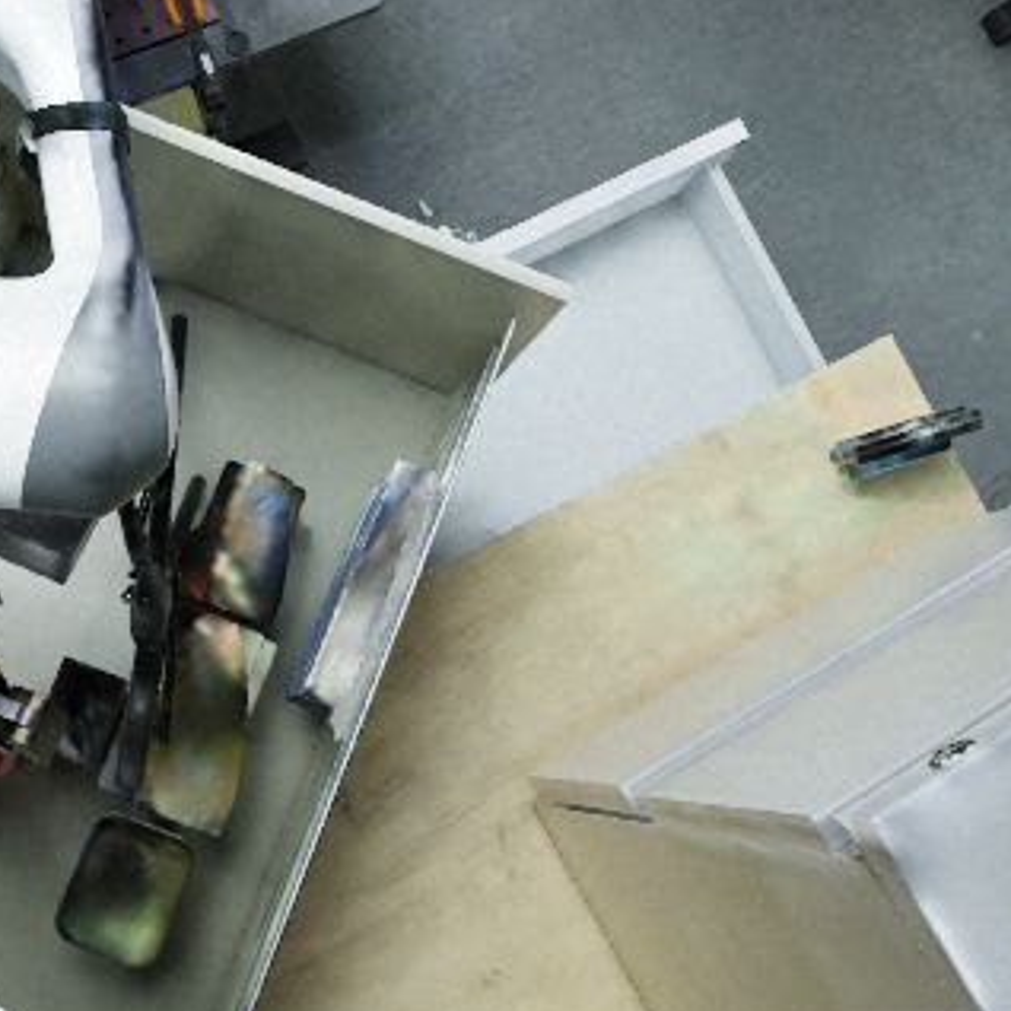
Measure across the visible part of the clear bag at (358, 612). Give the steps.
Physical span ~ 15.9 cm
Edges: (318, 711), (418, 467)
Span in the image = sqrt((418 - 318)**2 + (711 - 467)**2) = 264 px
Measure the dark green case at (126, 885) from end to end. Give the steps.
Physical span ~ 8.1 cm
Edges: (98, 956), (151, 823)
Span in the image = sqrt((151 - 98)**2 + (956 - 823)**2) = 143 px
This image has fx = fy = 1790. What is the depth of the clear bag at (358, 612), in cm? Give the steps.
Depth = focal length * physical span / span in the image = 1790 * 15.9 / 264 = 107.8 cm
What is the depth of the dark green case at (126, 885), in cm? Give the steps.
Depth = focal length * physical span / span in the image = 1790 * 8.1 / 143 = 101.4 cm
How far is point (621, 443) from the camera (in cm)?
154.3
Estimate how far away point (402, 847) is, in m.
1.333
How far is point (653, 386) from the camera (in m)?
1.554
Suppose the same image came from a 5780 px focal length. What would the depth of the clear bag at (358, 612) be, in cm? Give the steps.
Depth = focal length * physical span / span in the image = 5780 * 15.9 / 264 = 348.1 cm
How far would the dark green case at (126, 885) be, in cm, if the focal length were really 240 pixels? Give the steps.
Depth = focal length * physical span / span in the image = 240 * 8.1 / 143 = 13.6 cm
